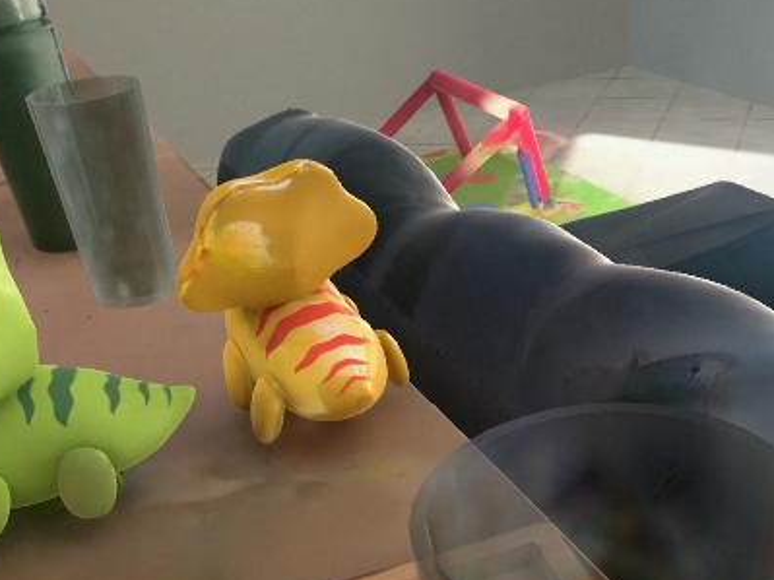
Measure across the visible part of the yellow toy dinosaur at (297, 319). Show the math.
Physical span: about 12.3 cm
Edges: (249, 176), (331, 420)
Span in the image = sqrt((331 - 249)^2 + (420 - 176)^2) = 257 px
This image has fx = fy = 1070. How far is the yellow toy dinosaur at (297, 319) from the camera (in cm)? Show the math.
Distance from the camera = focal length * physical span / span in the image = 1070 * 12.3 / 257 = 51.2 cm
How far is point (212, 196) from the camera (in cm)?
50.7
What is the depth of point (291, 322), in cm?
53.8
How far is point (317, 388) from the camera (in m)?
0.53
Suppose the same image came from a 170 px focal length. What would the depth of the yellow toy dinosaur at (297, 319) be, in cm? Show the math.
Distance from the camera = focal length * physical span / span in the image = 170 * 12.3 / 257 = 8.1 cm
